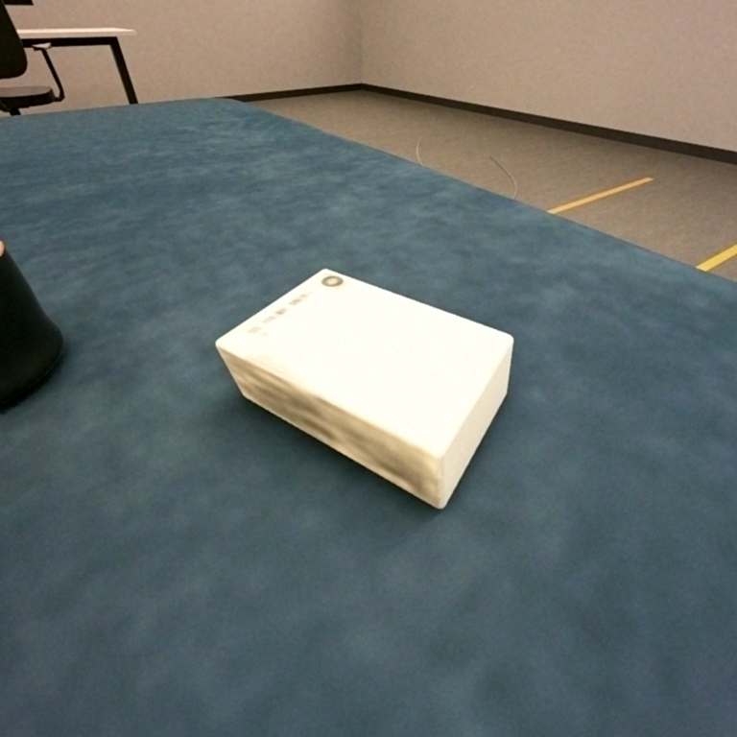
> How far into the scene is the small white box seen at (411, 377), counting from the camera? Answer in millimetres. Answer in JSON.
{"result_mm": 102}
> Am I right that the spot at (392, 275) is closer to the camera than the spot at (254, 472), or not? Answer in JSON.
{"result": false}
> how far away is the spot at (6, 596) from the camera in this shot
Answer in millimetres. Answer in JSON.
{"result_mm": 87}
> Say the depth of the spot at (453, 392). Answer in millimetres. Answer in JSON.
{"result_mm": 98}
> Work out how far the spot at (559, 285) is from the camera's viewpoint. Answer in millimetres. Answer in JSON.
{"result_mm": 186}
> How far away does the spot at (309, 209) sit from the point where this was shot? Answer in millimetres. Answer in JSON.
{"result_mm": 257}
